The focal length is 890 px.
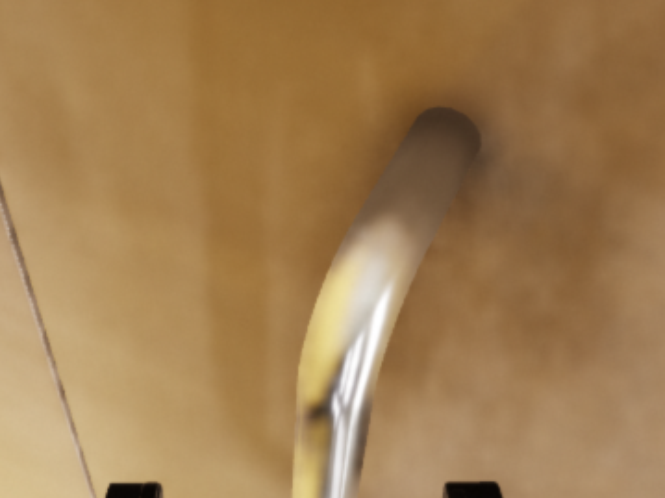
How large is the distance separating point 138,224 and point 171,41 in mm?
39

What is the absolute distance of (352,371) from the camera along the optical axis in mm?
85

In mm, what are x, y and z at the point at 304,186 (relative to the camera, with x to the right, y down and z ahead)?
(-4, -8, 117)

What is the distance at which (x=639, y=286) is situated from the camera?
10.5cm

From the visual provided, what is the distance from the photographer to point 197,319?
0.15 metres

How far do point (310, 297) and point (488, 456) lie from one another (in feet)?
0.13

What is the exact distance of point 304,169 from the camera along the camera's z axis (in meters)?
0.12

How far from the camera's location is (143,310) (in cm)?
15.7

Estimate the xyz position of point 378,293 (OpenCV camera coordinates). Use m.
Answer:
(0.004, 0.004, 0.084)

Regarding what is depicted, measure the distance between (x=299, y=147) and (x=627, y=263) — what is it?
0.136 feet

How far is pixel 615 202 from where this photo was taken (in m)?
0.10

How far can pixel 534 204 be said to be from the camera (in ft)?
0.34

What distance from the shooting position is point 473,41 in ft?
0.30

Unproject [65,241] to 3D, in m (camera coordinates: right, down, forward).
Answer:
(-0.047, -0.001, 0.153)

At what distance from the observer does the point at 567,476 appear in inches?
5.39

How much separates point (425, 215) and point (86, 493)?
0.18 m

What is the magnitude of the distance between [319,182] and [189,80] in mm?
21
